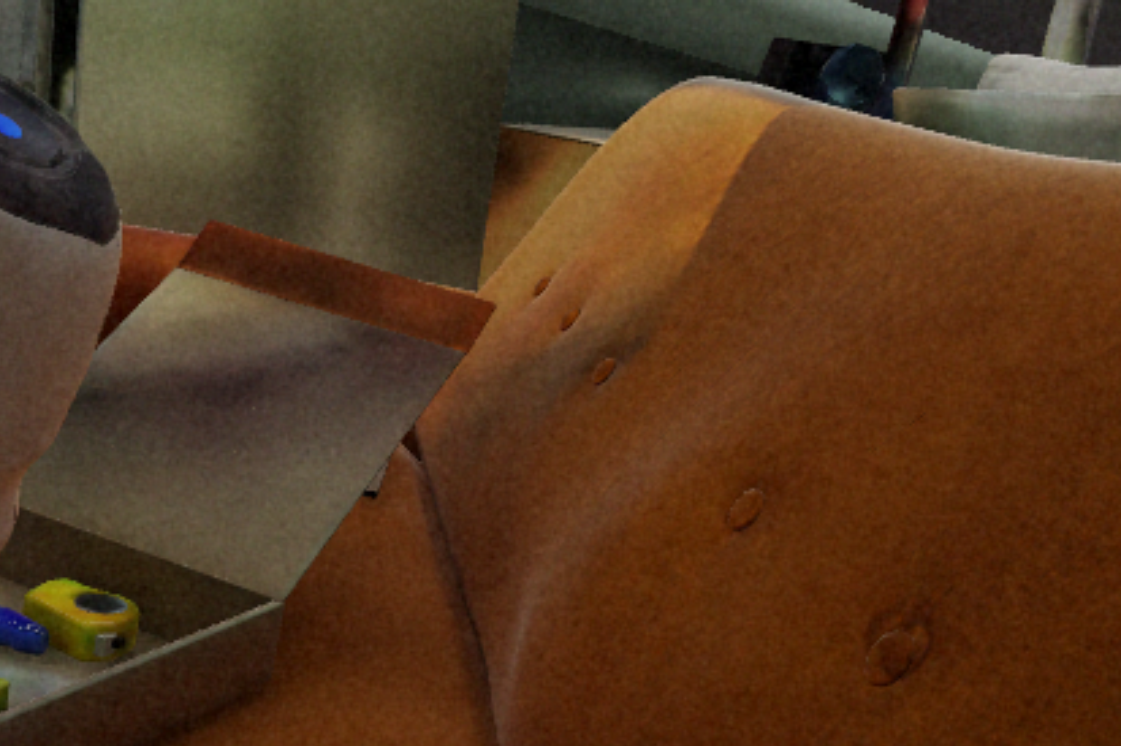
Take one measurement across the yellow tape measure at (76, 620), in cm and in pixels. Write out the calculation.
Real span: about 6.7 cm
Opposite edges: (25, 604), (135, 639)
Span in the image = sqrt((135 - 25)^2 + (639 - 604)^2) = 115 px
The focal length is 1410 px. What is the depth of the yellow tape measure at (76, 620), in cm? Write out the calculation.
Distance = focal length * real span / span in the image = 1410 * 6.7 / 115 = 82.1 cm
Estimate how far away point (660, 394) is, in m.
0.89
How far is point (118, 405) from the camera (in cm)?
97.5
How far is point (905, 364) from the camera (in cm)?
66.6
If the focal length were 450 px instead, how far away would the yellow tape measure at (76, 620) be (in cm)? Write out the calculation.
Distance = focal length * real span / span in the image = 450 * 6.7 / 115 = 26.2 cm
